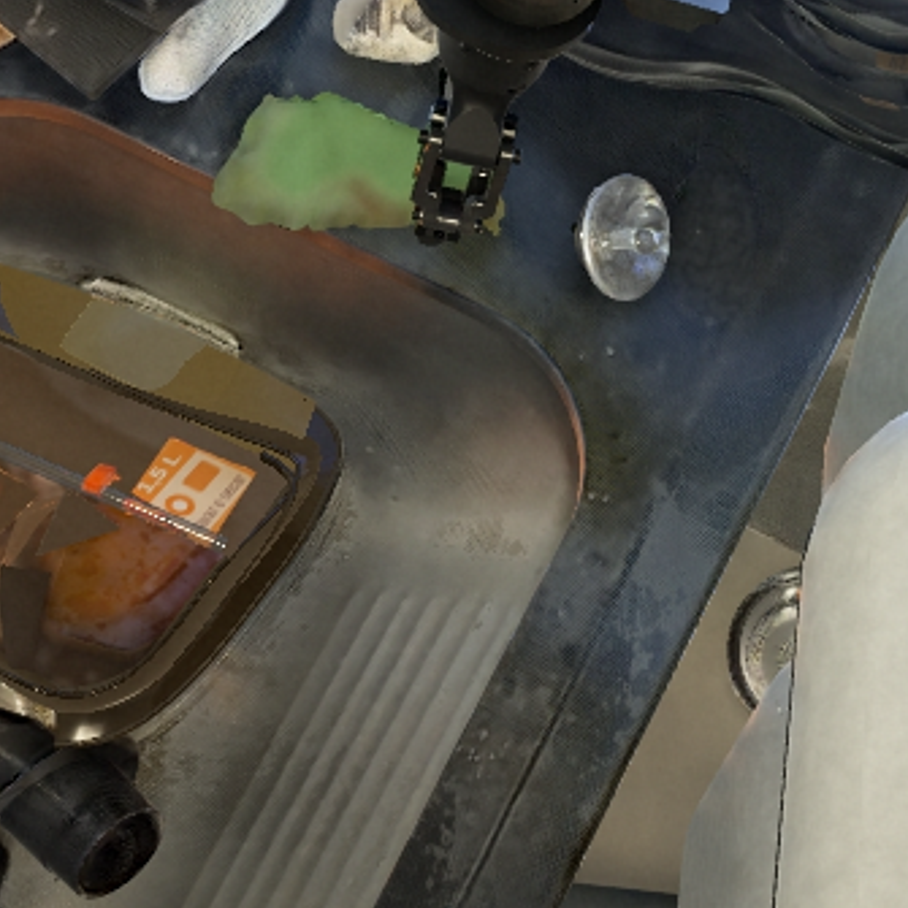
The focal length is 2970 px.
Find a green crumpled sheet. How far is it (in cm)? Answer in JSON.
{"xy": [283, 142], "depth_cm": 136.8}
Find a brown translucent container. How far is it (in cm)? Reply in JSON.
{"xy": [20, 429], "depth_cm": 142.5}
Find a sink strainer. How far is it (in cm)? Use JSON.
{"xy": [630, 231], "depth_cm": 137.4}
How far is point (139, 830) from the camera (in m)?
1.476
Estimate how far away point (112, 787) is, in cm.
144.8
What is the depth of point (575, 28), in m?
1.204
